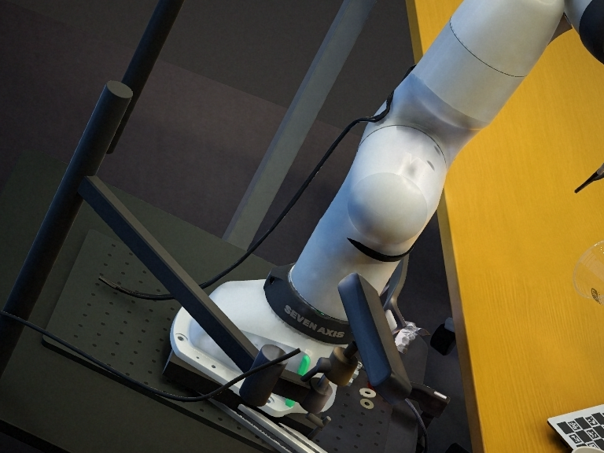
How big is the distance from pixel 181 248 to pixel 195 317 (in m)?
0.694

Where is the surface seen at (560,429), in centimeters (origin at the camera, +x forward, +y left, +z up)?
(317.7, -33.9, -26.5)

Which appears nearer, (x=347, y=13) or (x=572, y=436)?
(x=572, y=436)

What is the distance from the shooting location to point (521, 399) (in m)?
3.239

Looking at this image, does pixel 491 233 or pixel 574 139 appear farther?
pixel 574 139

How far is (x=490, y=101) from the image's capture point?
2.769 meters

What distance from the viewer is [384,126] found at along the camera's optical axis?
2857 millimetres

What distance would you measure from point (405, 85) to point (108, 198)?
1.328 ft

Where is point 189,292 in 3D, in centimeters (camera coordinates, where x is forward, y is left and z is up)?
(257.3, 11.9, -7.0)

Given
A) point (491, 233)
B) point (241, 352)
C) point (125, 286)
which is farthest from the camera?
point (491, 233)

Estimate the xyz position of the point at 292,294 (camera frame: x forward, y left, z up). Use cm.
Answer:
(293.3, 1.1, -8.2)

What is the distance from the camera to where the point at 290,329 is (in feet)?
9.647

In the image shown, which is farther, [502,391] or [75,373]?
[502,391]

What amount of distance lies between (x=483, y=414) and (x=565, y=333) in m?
0.317

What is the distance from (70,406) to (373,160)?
46.5 cm

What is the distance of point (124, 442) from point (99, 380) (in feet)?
0.358

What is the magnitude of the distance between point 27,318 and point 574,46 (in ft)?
5.776

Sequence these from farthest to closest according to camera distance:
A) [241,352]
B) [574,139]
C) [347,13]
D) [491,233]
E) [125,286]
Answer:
[347,13]
[574,139]
[491,233]
[125,286]
[241,352]

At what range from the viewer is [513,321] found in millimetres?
3400

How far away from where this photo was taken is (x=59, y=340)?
267.8 cm

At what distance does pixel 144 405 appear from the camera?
2.937 metres

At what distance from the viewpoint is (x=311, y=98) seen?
4986 mm

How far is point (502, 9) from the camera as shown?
2712mm
